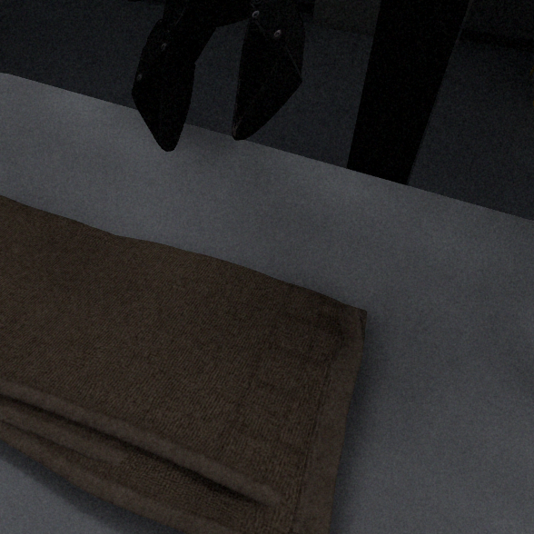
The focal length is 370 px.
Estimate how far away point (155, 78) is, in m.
0.234
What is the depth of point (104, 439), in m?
0.213
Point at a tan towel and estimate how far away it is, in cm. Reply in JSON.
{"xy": [178, 353], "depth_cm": 25.1}
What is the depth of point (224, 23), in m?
0.280
